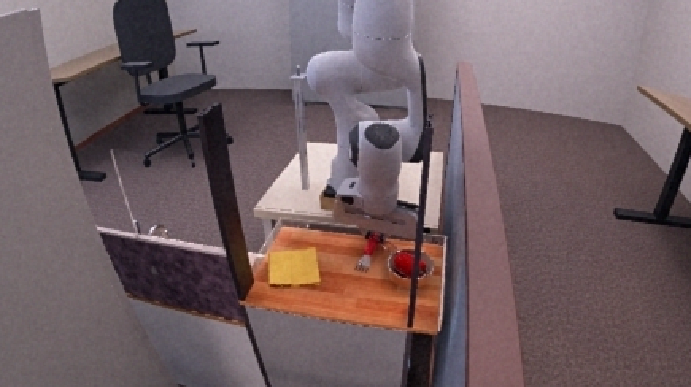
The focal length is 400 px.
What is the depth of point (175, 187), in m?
2.06
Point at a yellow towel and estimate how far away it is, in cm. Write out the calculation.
Position in the image: (297, 267)
Opposite edges: (268, 271), (317, 266)
Span in pixels = √((317 − 268)² + (271 − 266)²) = 49 px
Physical span ≈ 10.9 cm
Depth = focal length × physical span / span in pixels = 400 × 10.9 / 49 = 89.0 cm
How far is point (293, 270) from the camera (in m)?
0.84
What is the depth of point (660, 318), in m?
1.38
